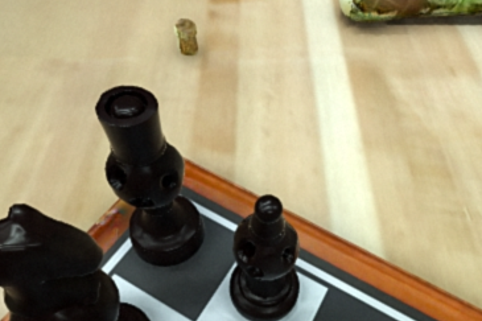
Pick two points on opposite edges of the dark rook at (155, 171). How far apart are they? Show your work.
True span ≈ 2.4 cm
Edge pixels: (112, 188), (184, 161)
Apparent span = √((184 − 112)² + (188 − 161)²) = 77 px
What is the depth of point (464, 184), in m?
0.223
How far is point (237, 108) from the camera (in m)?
0.240
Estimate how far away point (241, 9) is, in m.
0.301
